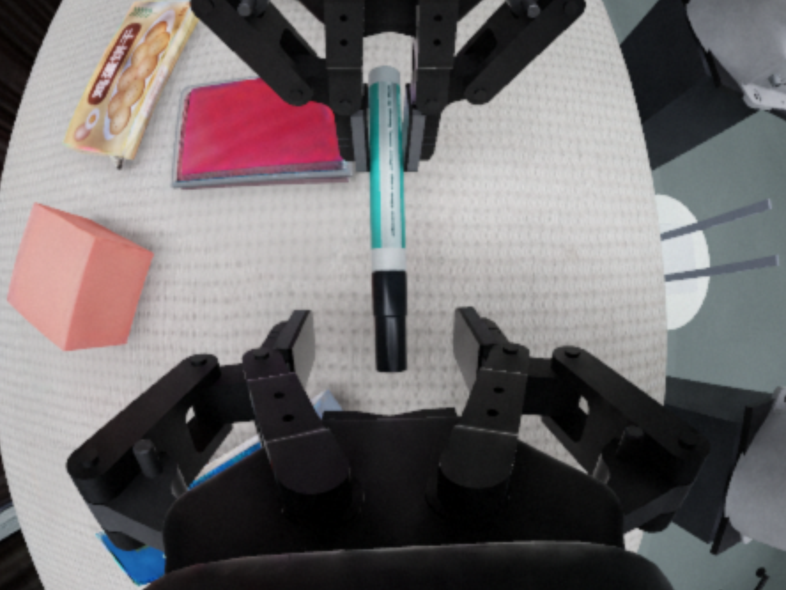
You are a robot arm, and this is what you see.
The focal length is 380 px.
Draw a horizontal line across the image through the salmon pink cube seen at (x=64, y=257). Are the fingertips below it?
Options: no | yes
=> yes
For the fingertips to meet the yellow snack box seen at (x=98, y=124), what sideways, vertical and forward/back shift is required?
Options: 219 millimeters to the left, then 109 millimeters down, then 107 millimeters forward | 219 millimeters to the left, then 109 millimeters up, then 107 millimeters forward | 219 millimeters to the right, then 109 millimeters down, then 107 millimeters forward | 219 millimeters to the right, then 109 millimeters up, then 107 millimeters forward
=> 219 millimeters to the left, then 109 millimeters up, then 107 millimeters forward
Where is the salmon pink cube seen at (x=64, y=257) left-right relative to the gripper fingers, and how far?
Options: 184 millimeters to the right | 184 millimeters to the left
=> 184 millimeters to the left
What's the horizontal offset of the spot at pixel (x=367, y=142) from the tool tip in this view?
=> 6 millimeters to the left
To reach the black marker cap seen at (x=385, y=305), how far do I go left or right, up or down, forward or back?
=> 1 millimeter to the right, then 7 millimeters up, then 13 millimeters forward
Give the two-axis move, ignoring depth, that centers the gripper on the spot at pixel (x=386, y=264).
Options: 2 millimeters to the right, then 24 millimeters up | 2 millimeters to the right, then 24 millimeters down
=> 2 millimeters to the right, then 24 millimeters up
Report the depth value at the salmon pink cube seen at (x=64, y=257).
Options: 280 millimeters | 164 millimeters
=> 164 millimeters
